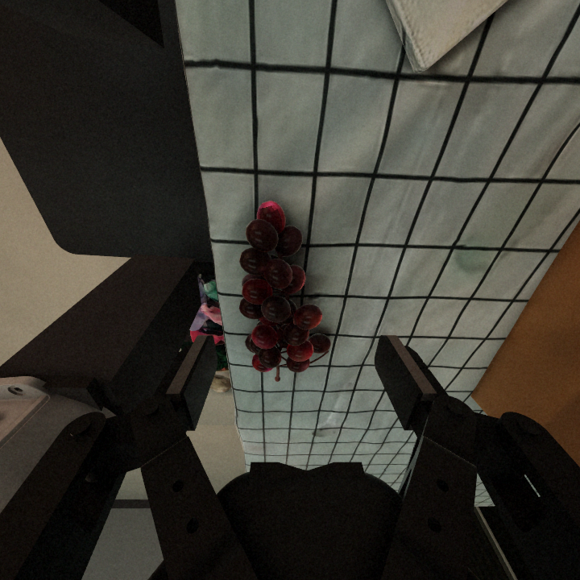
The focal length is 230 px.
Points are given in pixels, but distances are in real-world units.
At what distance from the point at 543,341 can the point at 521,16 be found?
229 mm

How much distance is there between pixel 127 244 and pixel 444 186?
0.872 m

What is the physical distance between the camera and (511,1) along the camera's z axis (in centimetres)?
11.5

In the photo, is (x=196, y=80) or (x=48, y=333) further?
(x=48, y=333)

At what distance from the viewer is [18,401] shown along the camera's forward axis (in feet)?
0.810

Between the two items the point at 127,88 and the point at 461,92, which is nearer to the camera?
the point at 461,92

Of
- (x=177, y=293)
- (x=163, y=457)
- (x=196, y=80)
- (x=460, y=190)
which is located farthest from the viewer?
(x=177, y=293)

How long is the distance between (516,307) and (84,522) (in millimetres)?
316

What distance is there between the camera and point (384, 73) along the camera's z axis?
127 millimetres

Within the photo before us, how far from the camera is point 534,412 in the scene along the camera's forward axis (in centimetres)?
22.7

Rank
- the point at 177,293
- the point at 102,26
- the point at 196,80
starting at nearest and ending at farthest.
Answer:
the point at 196,80, the point at 102,26, the point at 177,293

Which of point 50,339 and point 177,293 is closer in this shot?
point 50,339

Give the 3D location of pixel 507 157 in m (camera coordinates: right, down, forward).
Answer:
(0.135, -0.082, 0.150)

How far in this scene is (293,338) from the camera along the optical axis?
17.9 centimetres

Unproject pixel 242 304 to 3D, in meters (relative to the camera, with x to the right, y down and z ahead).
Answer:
(-0.037, 0.012, 0.177)

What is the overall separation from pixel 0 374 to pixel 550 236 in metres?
0.551

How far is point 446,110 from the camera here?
13.7 cm

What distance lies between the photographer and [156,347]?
15.37 inches

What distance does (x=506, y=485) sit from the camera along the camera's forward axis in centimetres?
7.4

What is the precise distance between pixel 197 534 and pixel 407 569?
4.0cm

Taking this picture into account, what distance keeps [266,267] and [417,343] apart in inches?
7.40

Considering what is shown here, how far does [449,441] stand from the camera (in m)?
0.067

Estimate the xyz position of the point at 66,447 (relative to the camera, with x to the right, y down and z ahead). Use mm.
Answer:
(-64, 45, 63)
